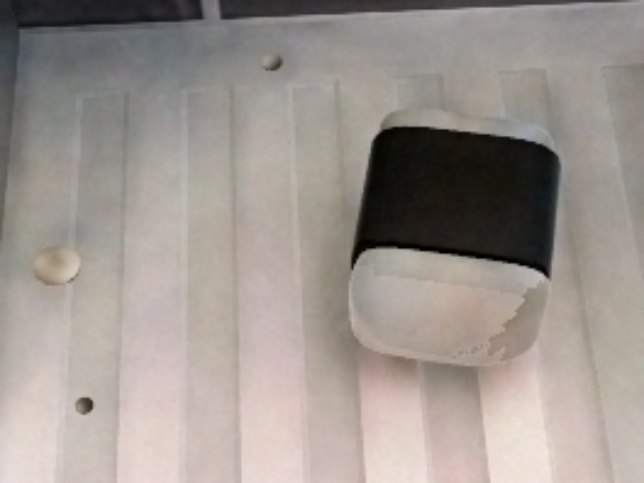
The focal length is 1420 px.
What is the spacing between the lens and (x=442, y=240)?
209 mm

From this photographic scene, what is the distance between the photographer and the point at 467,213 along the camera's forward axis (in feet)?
0.69

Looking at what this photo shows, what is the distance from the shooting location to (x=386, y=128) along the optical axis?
8.86 inches

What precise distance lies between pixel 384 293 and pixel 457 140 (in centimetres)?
2.7

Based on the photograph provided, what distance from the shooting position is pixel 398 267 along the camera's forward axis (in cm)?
20.9

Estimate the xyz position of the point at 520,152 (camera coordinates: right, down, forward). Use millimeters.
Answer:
(31, -14, 217)

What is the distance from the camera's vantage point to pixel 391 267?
0.21 m

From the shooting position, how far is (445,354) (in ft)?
0.71

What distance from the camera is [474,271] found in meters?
0.21

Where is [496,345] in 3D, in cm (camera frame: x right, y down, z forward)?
(2.7, 1.6, 21.7)

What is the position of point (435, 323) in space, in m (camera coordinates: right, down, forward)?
(0.017, 0.012, 0.213)

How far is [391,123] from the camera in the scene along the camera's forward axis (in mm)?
224

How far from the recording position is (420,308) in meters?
0.21
